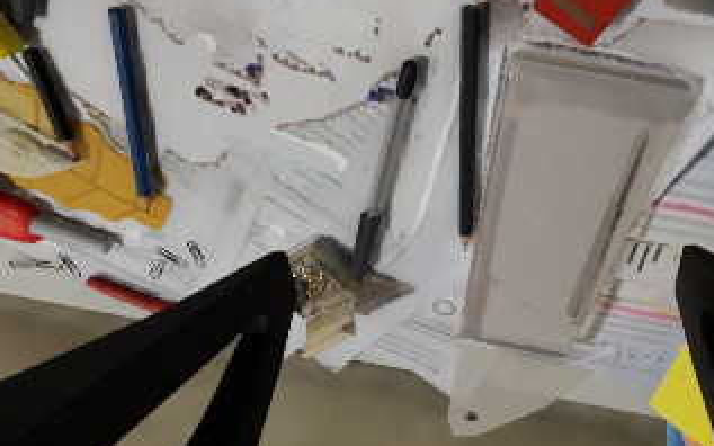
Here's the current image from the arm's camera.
The direct distance between the pen located at (x=399, y=100) and pixel (x=354, y=154) works out to 5.0 centimetres.
Measured from the camera, the orange-yellow paper cutout located at (x=91, y=183) is 34.7 centimetres away.
The distance separating the orange-yellow paper cutout located at (x=91, y=183) and the translucent pencil case located at (x=550, y=262) is roughly 26.7 centimetres.
The extra depth of the translucent pencil case located at (x=550, y=262) over pixel (x=181, y=372) is 16.1 centimetres.
The camera is separated from pixel (x=21, y=97) by 31.5 centimetres.
